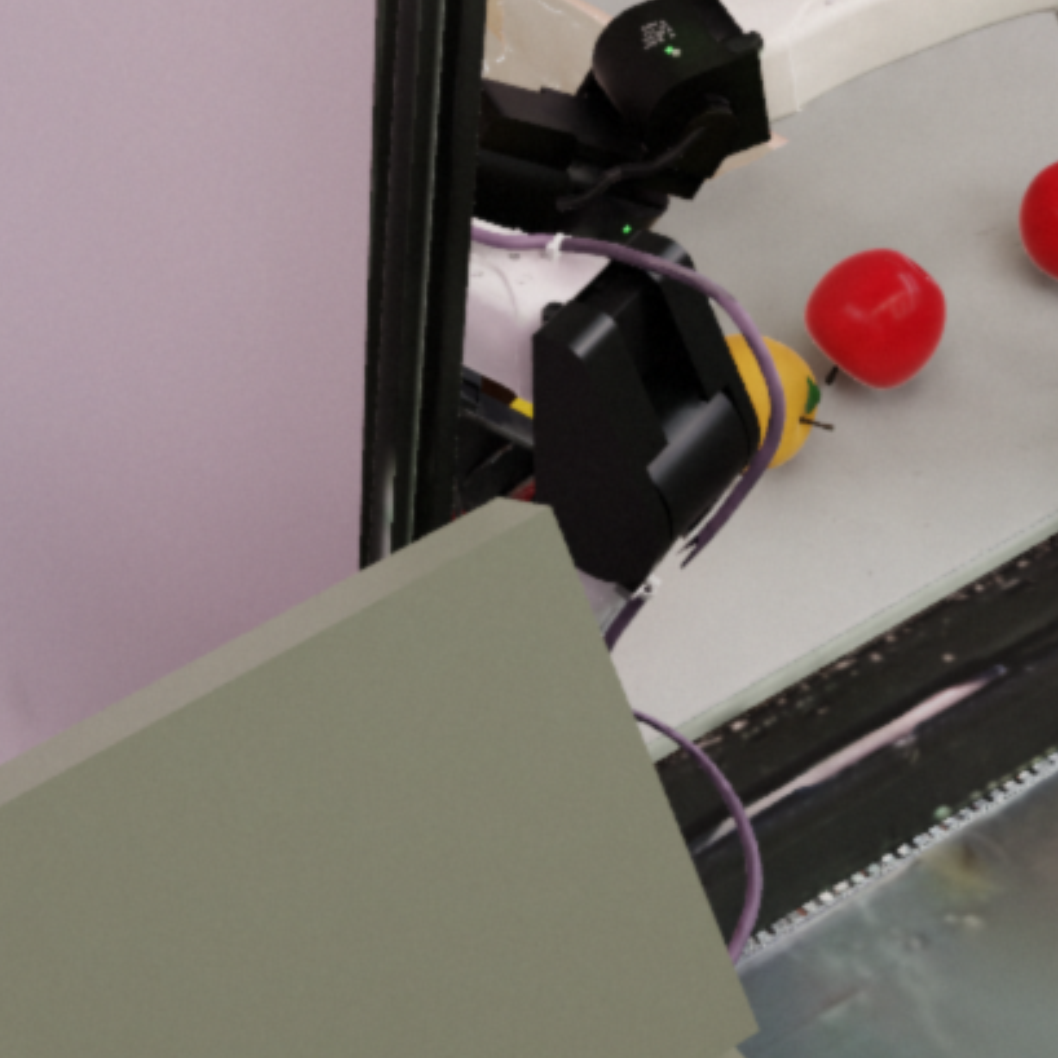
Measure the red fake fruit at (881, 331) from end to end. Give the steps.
Real size ~ 7.9 cm
Endpoints: (852, 253), (902, 385)
Size in the image = sqrt((902 - 852)**2 + (385 - 253)**2) = 141 px
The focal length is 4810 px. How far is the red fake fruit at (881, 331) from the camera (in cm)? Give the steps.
Distance = focal length * real size / size in the image = 4810 * 7.9 / 141 = 269.5 cm
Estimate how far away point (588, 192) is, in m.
2.316
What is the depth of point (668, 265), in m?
2.057
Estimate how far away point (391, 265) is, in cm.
158.0
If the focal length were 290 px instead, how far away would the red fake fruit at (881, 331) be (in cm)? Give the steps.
Distance = focal length * real size / size in the image = 290 * 7.9 / 141 = 16.2 cm
